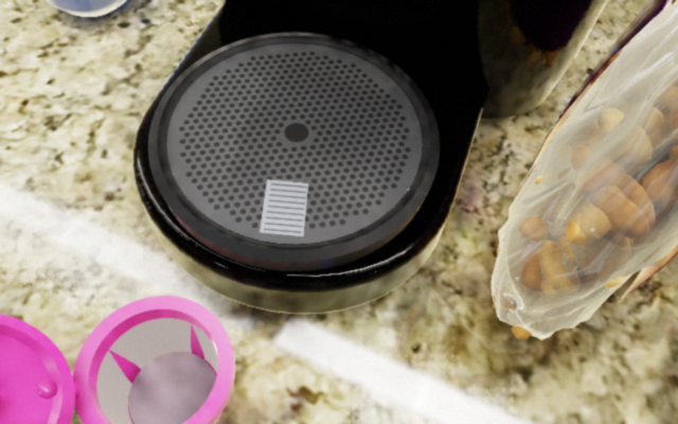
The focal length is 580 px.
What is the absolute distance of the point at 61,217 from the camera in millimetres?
265

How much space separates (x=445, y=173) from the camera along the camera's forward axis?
0.251 meters

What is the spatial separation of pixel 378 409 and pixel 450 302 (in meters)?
0.056

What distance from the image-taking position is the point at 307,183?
233mm

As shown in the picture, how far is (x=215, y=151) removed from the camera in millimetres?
239

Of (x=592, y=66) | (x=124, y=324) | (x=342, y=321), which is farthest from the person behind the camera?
(x=592, y=66)

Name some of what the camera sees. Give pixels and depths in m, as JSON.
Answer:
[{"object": "coffee maker drip tray", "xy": [341, 184], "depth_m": 0.233}]

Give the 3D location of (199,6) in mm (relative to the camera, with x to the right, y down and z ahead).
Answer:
(-82, -121, 343)

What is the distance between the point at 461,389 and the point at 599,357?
61 millimetres

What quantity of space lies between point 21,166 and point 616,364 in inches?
11.12

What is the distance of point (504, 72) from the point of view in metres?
0.274

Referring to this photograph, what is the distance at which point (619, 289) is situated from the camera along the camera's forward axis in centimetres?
26.0

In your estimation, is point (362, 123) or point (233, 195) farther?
point (362, 123)

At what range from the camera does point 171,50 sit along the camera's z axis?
1.062 feet

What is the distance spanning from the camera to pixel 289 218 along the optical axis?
0.735ft

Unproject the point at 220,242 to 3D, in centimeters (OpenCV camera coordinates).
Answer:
(-4.4, 1.1, 21.6)

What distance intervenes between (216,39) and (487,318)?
184 mm

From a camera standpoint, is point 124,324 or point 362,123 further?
point 362,123
